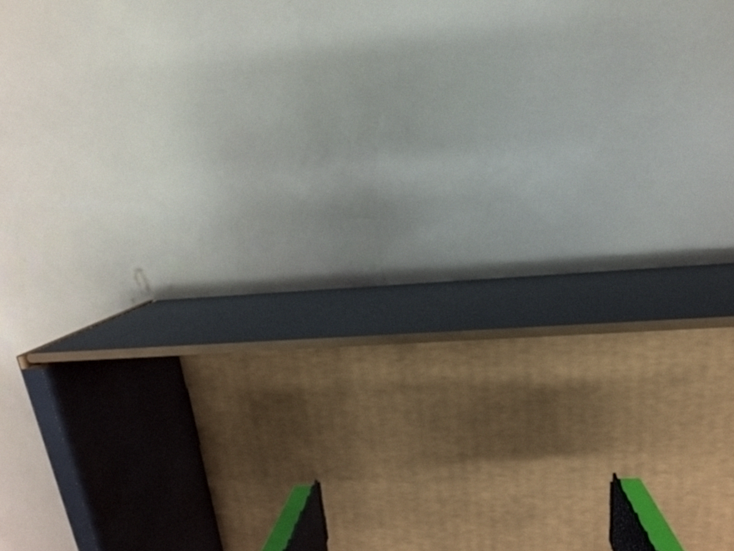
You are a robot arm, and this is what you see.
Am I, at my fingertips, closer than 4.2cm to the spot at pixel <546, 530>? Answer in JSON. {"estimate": false}
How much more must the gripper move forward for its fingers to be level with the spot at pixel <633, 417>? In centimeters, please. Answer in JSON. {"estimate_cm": 2.8}
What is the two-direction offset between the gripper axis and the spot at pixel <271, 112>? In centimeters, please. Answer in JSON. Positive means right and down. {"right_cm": -6.6, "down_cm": -11.8}
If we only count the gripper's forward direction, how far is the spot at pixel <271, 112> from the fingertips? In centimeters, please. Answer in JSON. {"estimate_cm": 3.0}
